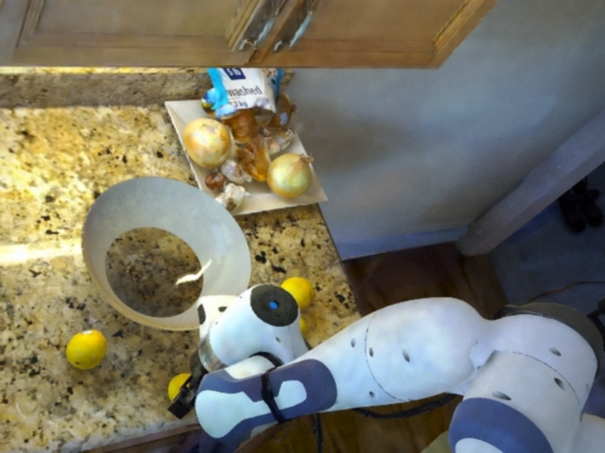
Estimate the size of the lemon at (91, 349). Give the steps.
Actual span ≈ 6.2 cm
Opposite edges: (66, 349), (106, 349)
Span in the image = 106 - 66 = 40 px
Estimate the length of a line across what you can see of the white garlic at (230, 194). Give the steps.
Actual span ≈ 4.4 cm
Opposite edges: (224, 188), (241, 203)
Span in the image = √((241 - 224)² + (203 - 188)²) = 23 px
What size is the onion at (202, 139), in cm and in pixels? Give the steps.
Actual span ≈ 9.5 cm
Opposite edges: (184, 129), (228, 154)
Span in the image = √((228 - 184)² + (154 - 129)²) = 51 px
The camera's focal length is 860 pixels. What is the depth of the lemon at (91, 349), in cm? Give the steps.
Distance = focal length × actual span / span in the image = 860 × 6.2 / 40 = 133.3 cm
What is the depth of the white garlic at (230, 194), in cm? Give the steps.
Distance = focal length × actual span / span in the image = 860 × 4.4 / 23 = 164.5 cm
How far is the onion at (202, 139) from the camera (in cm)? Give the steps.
Distance = focal length × actual span / span in the image = 860 × 9.5 / 51 = 160.2 cm
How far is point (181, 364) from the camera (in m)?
1.462
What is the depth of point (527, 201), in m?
2.953
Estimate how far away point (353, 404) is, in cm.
98.7
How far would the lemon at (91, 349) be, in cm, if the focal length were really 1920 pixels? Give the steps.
Distance = focal length × actual span / span in the image = 1920 × 6.2 / 40 = 297.6 cm
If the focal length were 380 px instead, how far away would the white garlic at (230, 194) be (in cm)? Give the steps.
Distance = focal length × actual span / span in the image = 380 × 4.4 / 23 = 72.7 cm
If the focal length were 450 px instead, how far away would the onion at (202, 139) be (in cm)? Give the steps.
Distance = focal length × actual span / span in the image = 450 × 9.5 / 51 = 83.8 cm
